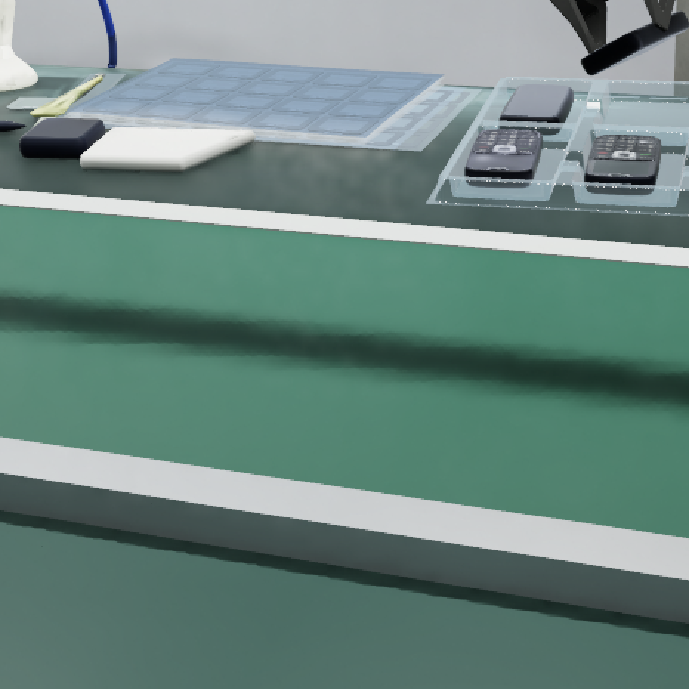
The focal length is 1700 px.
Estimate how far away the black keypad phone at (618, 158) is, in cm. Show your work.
True size ≈ 5.4 cm
Endpoints: (588, 157), (660, 161)
Size in the image = √((660 - 588)² + (161 - 157)²) = 72 px
Distance = focal length × true size / size in the image = 1700 × 5.4 / 72 = 127.5 cm
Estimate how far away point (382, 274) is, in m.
1.135
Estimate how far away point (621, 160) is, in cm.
130.3
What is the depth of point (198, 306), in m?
1.090
